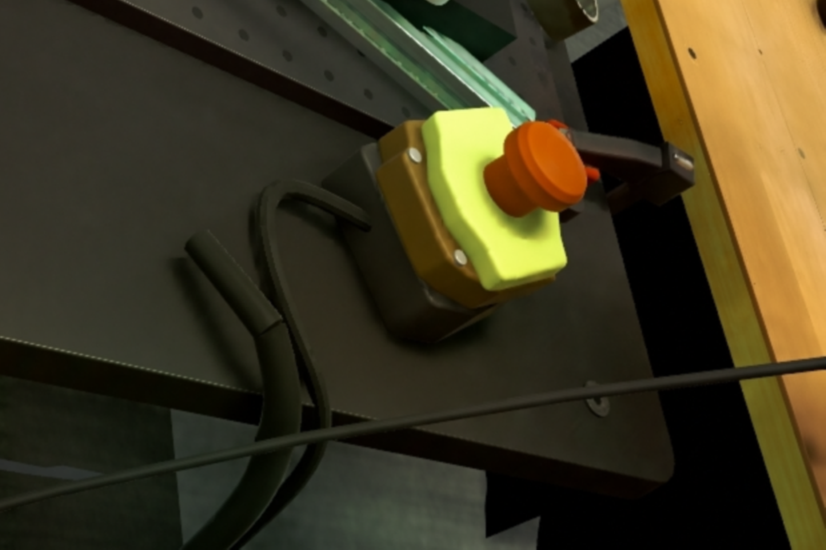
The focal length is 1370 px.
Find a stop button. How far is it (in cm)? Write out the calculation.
Pixel: (491, 247)
Opposite edges: (356, 264), (577, 153)
Span in the image = sqrt((577 - 356)**2 + (264 - 153)**2) = 247 px
Real span ~ 10.5 cm
Depth = focal length * real span / span in the image = 1370 * 10.5 / 247 = 58.2 cm
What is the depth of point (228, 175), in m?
0.564
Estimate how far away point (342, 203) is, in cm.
58.1
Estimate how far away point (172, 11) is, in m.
0.566
